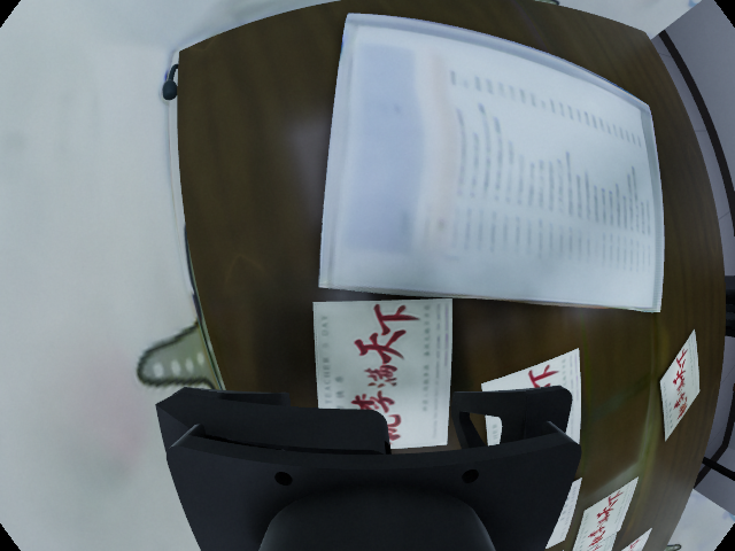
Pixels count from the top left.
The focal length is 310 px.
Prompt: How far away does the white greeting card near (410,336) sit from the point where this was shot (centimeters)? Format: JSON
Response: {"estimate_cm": 19.4}

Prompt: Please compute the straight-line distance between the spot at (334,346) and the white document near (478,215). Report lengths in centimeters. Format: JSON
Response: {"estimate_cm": 12.8}

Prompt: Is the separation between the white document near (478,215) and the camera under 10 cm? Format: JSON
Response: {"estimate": false}

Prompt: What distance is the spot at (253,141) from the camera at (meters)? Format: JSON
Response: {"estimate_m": 0.191}

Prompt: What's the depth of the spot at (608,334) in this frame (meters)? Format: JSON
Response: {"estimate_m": 0.201}

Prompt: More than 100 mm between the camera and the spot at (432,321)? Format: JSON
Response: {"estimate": true}

